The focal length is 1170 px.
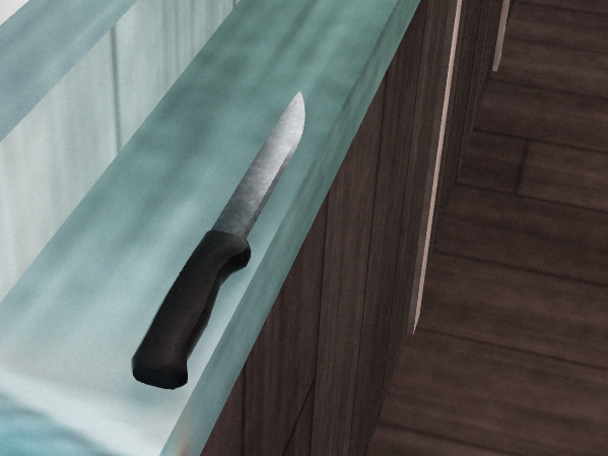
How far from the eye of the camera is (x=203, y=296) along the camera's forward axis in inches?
21.96

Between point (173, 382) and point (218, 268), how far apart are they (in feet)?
0.261

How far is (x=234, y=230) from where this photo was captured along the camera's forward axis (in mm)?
617

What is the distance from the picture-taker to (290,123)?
717mm

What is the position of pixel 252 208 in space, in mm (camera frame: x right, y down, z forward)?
(-28, -10, 635)

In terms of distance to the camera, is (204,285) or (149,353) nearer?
(149,353)

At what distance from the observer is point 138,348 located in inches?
20.71

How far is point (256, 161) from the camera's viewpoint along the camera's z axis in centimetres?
67.5

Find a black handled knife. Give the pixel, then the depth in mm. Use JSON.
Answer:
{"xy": [190, 314], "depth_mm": 545}

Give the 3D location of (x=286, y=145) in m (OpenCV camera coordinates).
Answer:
(-0.010, -0.049, 0.694)

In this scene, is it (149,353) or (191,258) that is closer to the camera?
(149,353)

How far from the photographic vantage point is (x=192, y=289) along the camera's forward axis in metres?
0.560

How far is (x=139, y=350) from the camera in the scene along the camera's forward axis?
523 millimetres

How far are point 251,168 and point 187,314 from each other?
0.483 feet

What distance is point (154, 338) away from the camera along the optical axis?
52.9 cm

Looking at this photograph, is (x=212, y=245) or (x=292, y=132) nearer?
(x=212, y=245)

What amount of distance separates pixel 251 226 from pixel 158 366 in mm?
127
